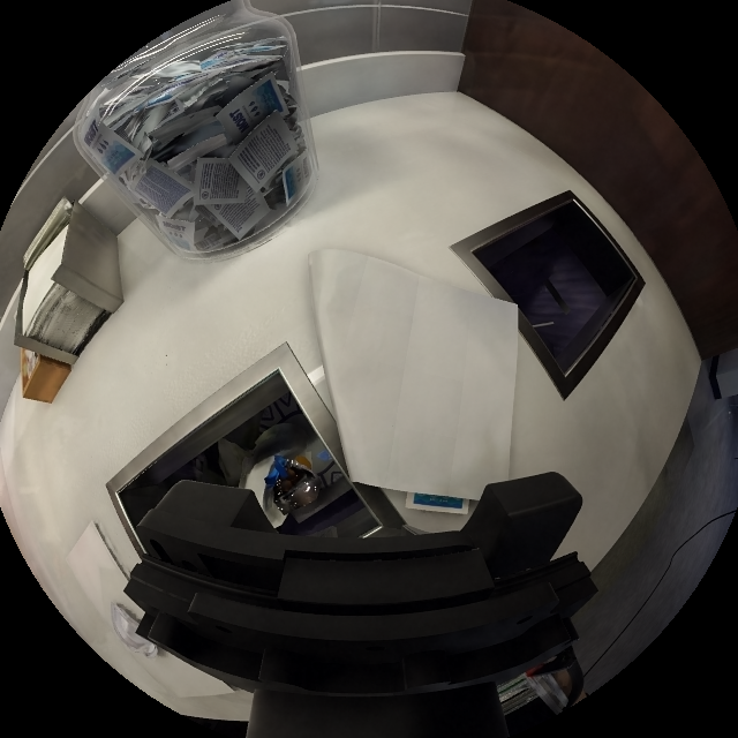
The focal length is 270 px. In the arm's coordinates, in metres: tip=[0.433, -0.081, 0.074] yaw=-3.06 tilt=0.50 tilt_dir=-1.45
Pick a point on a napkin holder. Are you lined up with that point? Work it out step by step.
Napkin holder: at (90, 261)
Spot straight below the gripper: (369, 505)
Offset right in the image: about -0.330 m
Offset up in the image: about 0.234 m
Image right, in the arm's axes = (cos(yaw), sin(yaw)) = (cos(-3.06), sin(-3.06)) = (-0.997, -0.082)
Image up, in the arm's axes = (-sin(yaw), cos(yaw)) = (0.082, -0.997)
Move = offset right * image right + offset up * image up = -0.330 * (-0.997, -0.082) + 0.234 * (0.082, -0.997) = (0.348, -0.206) m
Target = tip + move = (0.433, -0.081) + (0.348, -0.206) = (0.781, -0.287) m
Distance to move = sqrt(0.348^2 + (-0.206)^2) = 0.404 m
Lined up (within 0.02 m)? 0.404 >= 0.02, so no
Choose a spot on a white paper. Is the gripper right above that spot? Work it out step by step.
White paper: at (450, 352)
Spot straight below the gripper: (369, 505)
Offset right in the image: about 0.069 m
Offset up in the image: about 0.122 m
Image right, in the arm's axes = (cos(yaw), sin(yaw)) = (cos(-3.06), sin(-3.06)) = (-0.997, -0.082)
Image up, in the arm's axes = (-sin(yaw), cos(yaw)) = (0.082, -0.997)
Move = offset right * image right + offset up * image up = 0.069 * (-0.997, -0.082) + 0.122 * (0.082, -0.997) = (-0.059, -0.127) m
Target = tip + move = (0.433, -0.081) + (-0.059, -0.127) = (0.374, -0.208) m
Distance to move = sqrt((-0.059)^2 + (-0.127)^2) = 0.140 m
Lined up (within 0.02 m)? 0.140 >= 0.02, so no
